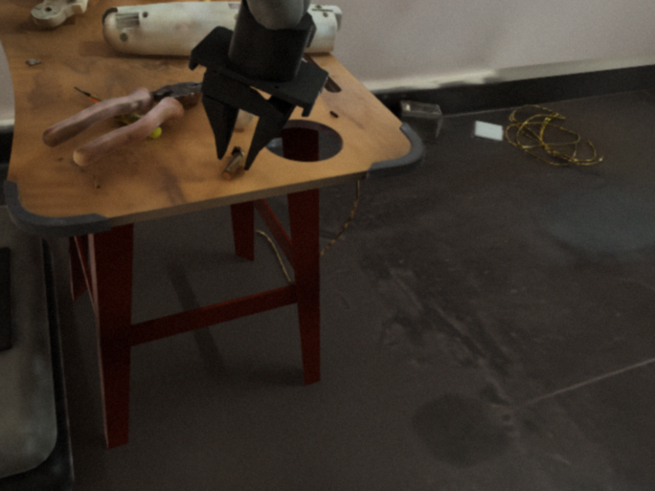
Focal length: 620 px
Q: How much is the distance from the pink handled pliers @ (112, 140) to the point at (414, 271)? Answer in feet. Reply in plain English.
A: That's roughly 2.7 ft.
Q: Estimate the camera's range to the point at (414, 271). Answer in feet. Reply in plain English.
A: Looks like 4.2 ft.
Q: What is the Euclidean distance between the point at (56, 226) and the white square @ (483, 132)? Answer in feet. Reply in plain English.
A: Just about 4.8 ft.
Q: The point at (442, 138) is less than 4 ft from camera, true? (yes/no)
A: no
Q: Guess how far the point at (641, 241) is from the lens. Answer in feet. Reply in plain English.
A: Maybe 4.7 ft.
